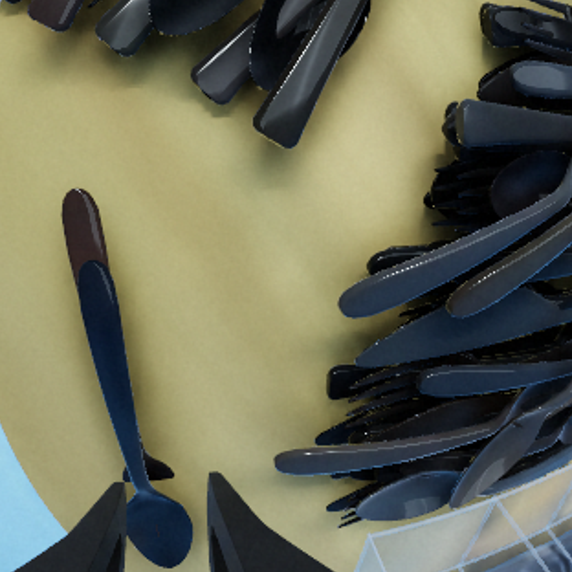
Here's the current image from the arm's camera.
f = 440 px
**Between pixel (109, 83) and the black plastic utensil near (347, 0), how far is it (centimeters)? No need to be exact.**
About 7 centimeters.

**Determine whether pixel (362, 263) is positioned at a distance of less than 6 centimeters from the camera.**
No.

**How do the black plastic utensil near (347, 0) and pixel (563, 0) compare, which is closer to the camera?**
The black plastic utensil near (347, 0).

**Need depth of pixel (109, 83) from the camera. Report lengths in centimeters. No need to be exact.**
About 10 centimeters.

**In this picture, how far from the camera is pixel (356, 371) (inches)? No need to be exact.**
About 6 inches.

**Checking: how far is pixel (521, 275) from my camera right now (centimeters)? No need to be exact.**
About 12 centimeters.

